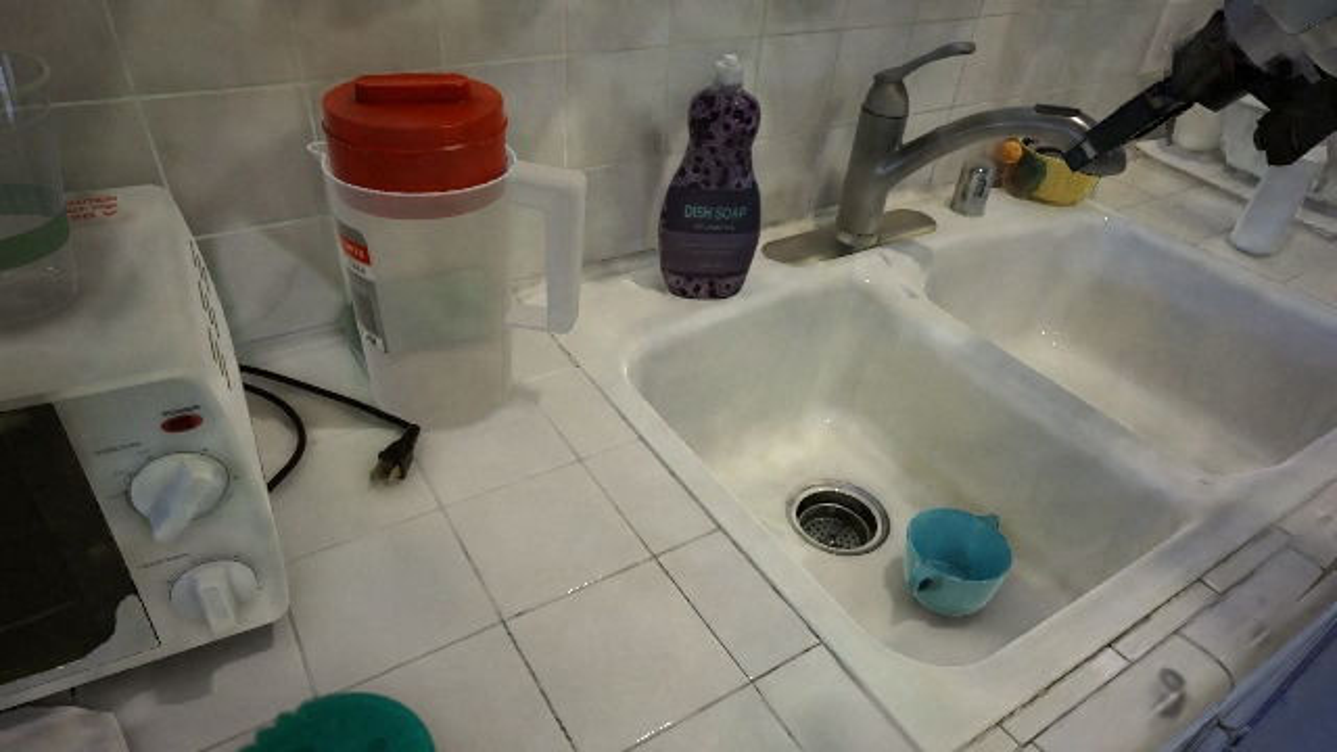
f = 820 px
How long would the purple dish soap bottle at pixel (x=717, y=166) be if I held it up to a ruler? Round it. 8 inches
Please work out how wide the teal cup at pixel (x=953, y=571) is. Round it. 4 inches
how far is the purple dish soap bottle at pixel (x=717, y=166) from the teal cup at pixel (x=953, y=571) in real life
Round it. 19 inches
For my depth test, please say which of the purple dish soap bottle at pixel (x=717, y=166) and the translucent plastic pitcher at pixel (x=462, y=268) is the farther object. the purple dish soap bottle
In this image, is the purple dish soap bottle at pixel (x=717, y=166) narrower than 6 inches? yes
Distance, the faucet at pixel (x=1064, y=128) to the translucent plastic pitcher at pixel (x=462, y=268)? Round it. 23 inches
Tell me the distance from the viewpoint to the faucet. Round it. 31 inches
